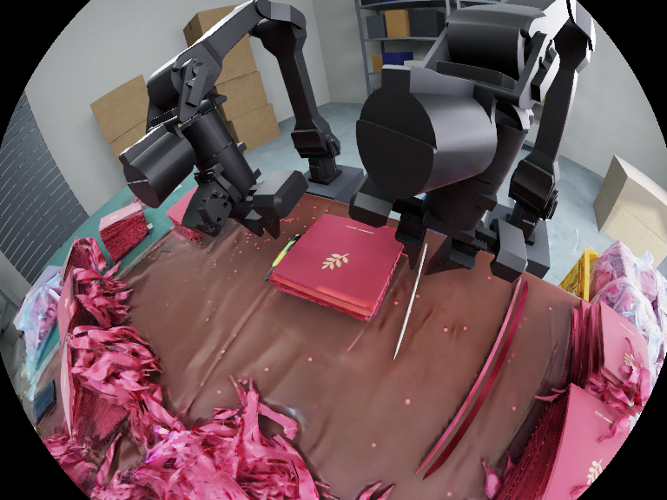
Report the depth value at the dark red ribbon near (458, 433). Tell me briefly.
Looks like 7.2 inches.
Report the depth value at the point at (218, 324). Tell me briefly.
Looks like 13.3 inches.
Report the depth value at the point at (402, 325). Tell me briefly.
Looks like 11.6 inches.
Report the depth value at the point at (419, 285). Tell me briefly.
Looks like 13.1 inches.
Report the depth value at the point at (386, 478). Tell me briefly.
Looks like 6.6 inches.
Report the depth value at the point at (432, 86). Tell me briefly.
Looks like 3.3 inches.
